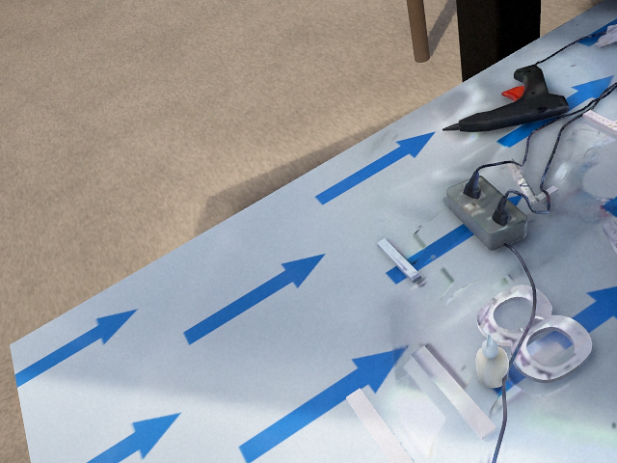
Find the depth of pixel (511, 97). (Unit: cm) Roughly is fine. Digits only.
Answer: 114
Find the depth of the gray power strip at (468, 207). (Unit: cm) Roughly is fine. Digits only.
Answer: 94
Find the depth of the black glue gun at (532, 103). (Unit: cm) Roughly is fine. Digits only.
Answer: 110
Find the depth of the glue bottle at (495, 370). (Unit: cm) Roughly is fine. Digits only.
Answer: 75
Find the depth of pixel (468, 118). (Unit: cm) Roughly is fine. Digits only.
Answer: 112
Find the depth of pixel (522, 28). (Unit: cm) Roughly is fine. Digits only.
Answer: 156
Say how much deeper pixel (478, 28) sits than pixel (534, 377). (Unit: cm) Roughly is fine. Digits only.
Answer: 82
